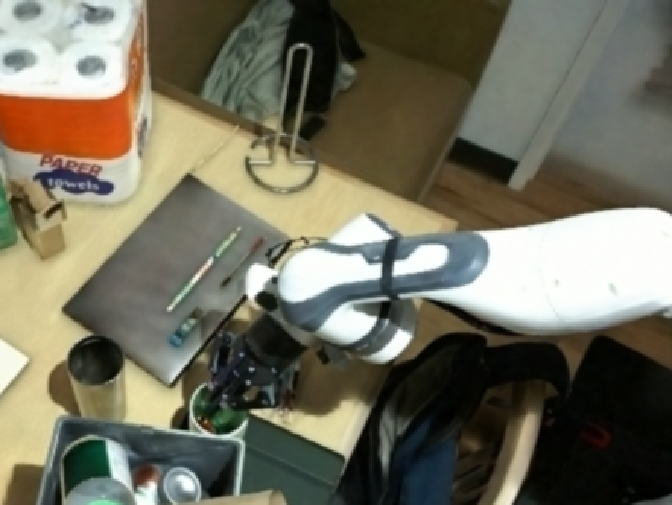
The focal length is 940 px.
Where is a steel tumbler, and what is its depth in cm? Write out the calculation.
Position in the image: (107, 370)
Endpoints: (71, 379), (124, 376)
Apparent size = √((124 − 71)² + (379 − 376)²) = 53 px
Physical size ≈ 7.4 cm
Distance = focal length × physical size ÷ apparent size = 940 × 7.4 ÷ 53 = 131.2 cm
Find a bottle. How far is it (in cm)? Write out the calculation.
Position in the image: (93, 476)
Endpoints: (62, 490), (130, 479)
Apparent size = √((130 − 62)² + (490 − 479)²) = 69 px
Physical size ≈ 7.5 cm
Distance = focal length × physical size ÷ apparent size = 940 × 7.5 ÷ 69 = 102.2 cm
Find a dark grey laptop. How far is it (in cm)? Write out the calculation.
Position in the image: (183, 241)
Endpoints: (129, 236), (229, 319)
Apparent size = √((229 − 129)² + (319 − 236)²) = 130 px
Physical size ≈ 22.8 cm
Distance = focal length × physical size ÷ apparent size = 940 × 22.8 ÷ 130 = 164.9 cm
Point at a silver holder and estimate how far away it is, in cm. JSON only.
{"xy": [248, 161], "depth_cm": 170.8}
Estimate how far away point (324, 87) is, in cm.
211.4
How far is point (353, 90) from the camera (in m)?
2.193
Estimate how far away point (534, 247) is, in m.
0.888
